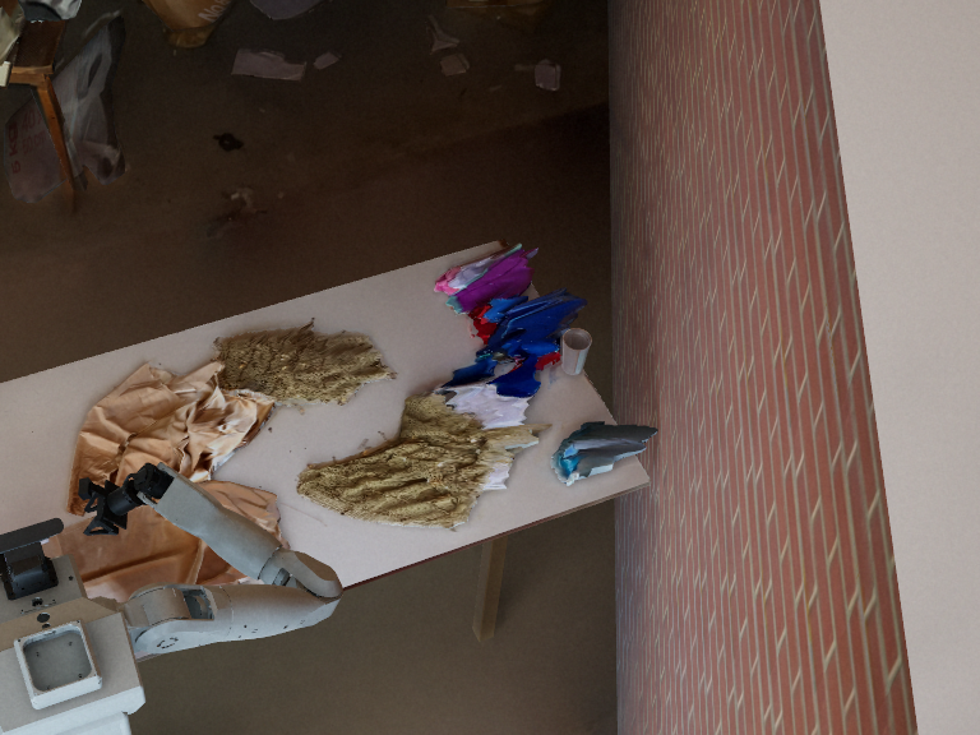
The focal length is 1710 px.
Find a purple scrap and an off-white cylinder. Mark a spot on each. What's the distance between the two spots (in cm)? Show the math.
Purple scrap: pixel (503, 283), depth ~ 472.6 cm
Off-white cylinder: pixel (574, 366), depth ~ 452.3 cm
Offset in the image plane ~ 29.6 cm
Depth offset = 472.6 - 452.3 = 20.3 cm
Straight-line distance = sqrt(offset in the image plane**2 + depth offset**2) = sqrt(29.6**2 + 20.3**2) = 35.9 cm
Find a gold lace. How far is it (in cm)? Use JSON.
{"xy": [419, 462], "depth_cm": 430.2}
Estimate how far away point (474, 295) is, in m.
4.692
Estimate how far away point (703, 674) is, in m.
3.496
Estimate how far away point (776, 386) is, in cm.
297.0
